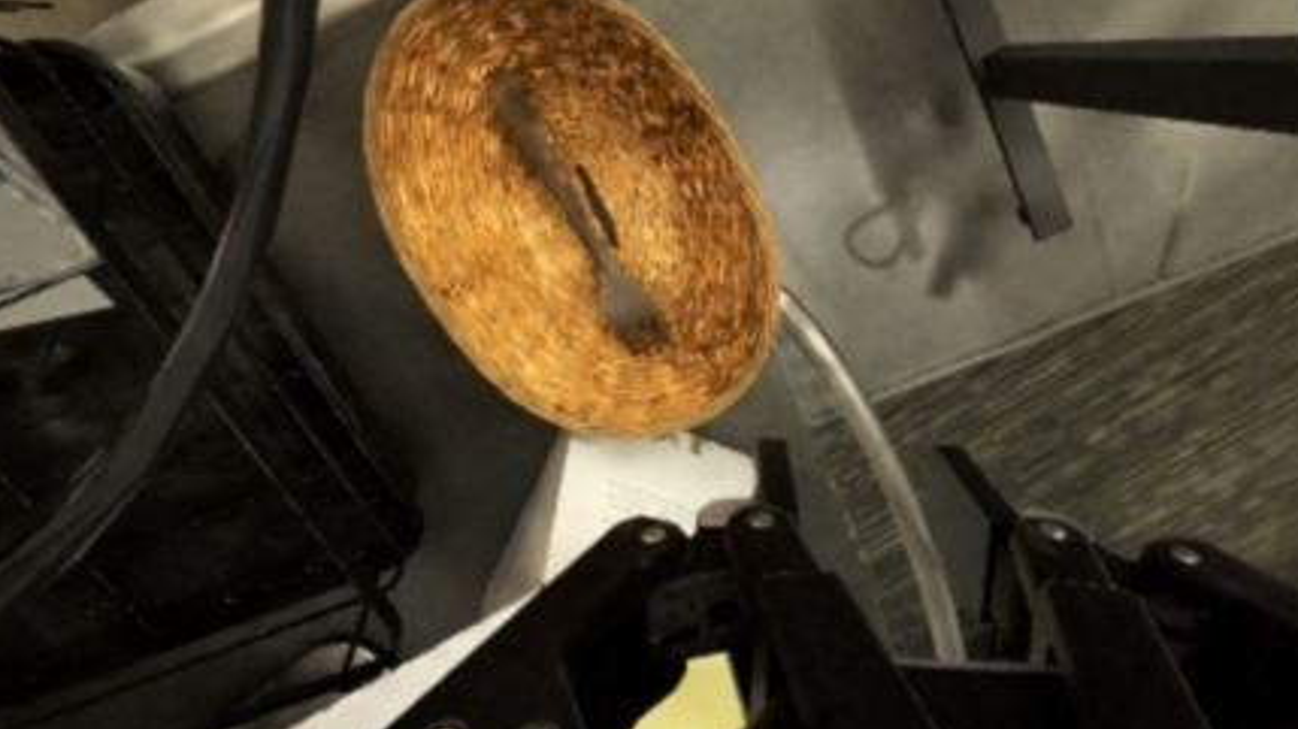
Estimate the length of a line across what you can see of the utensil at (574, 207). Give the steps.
True span: about 14.5 cm
Edges: (499, 70), (641, 329)
Span in the image = sqrt((641 - 499)^2 + (329 - 70)^2) = 295 px
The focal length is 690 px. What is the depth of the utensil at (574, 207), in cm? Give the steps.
Distance = focal length * true span / span in the image = 690 * 14.5 / 295 = 33.9 cm
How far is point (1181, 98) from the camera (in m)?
0.68
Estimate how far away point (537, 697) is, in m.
0.08
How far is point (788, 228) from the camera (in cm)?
127.0
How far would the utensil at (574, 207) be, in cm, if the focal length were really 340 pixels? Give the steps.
Distance = focal length * true span / span in the image = 340 * 14.5 / 295 = 16.7 cm
